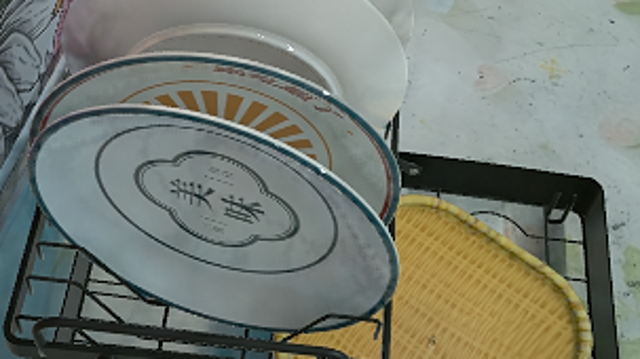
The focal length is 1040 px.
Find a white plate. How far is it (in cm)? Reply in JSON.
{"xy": [256, 199], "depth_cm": 53.1}
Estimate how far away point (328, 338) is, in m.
0.753
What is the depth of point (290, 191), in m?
0.515
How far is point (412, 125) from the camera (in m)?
0.949
